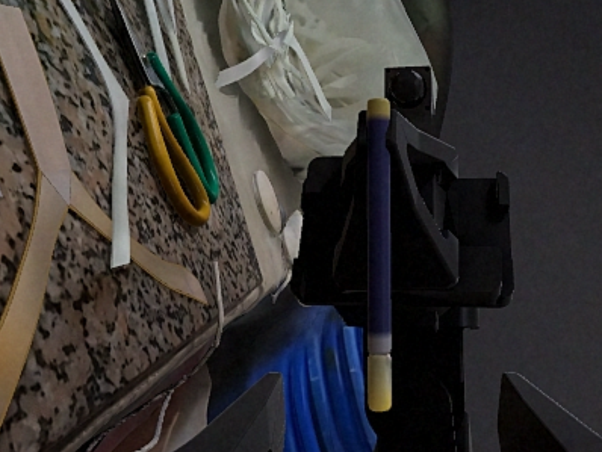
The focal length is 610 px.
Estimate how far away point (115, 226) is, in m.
0.329
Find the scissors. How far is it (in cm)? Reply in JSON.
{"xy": [150, 70], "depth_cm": 43.0}
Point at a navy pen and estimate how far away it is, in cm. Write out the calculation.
Location: (380, 372)
Edge pixels: (379, 98), (379, 411)
Span in the image = 411 - 98 = 313 px
Real span ≈ 10.5 cm
Depth = focal length × real span / span in the image = 610 × 10.5 / 313 = 20.5 cm
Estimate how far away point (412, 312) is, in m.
0.302
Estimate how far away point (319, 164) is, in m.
0.293
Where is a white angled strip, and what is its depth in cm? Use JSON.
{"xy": [121, 130], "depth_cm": 37.4}
